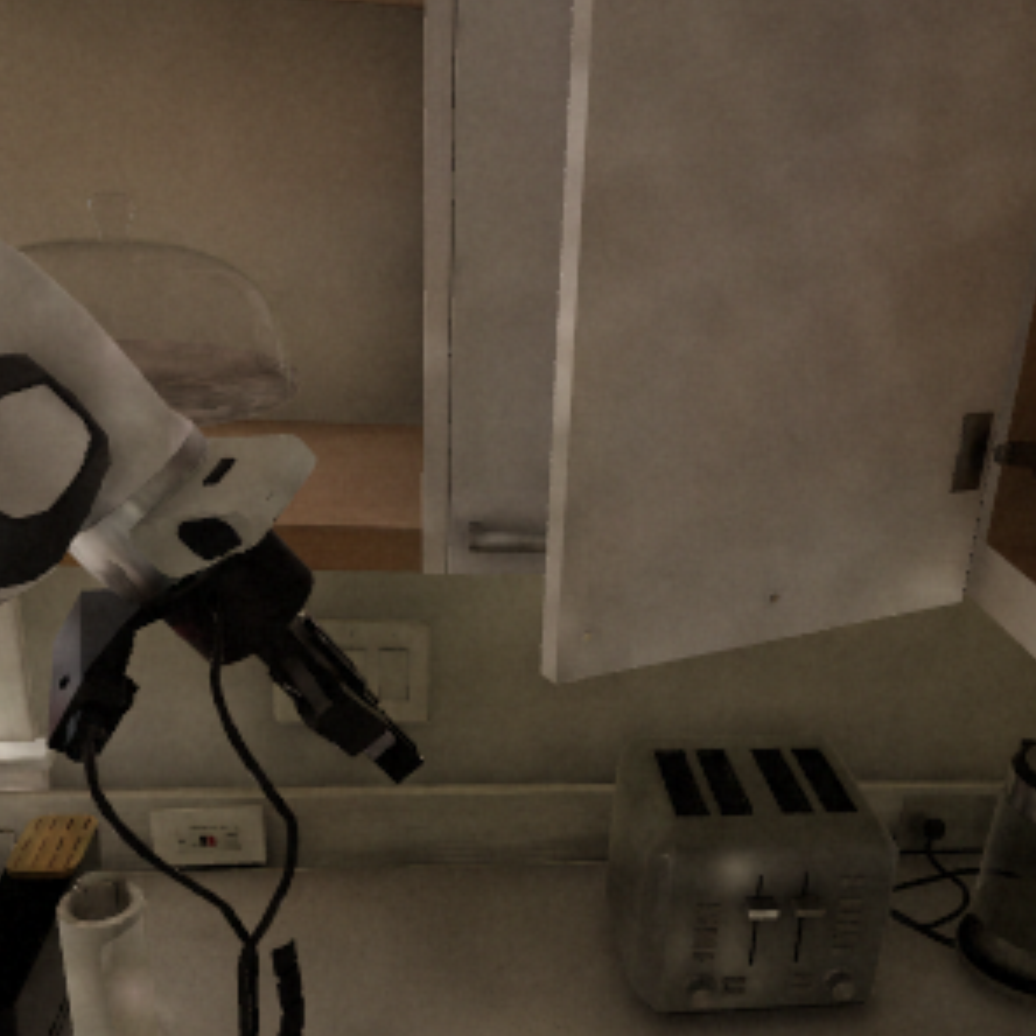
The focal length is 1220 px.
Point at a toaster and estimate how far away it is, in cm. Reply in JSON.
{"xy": [691, 890], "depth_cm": 118.8}
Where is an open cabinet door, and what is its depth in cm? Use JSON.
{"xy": [757, 365], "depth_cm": 80.0}
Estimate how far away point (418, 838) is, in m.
1.451
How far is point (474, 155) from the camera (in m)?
0.862
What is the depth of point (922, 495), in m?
0.935
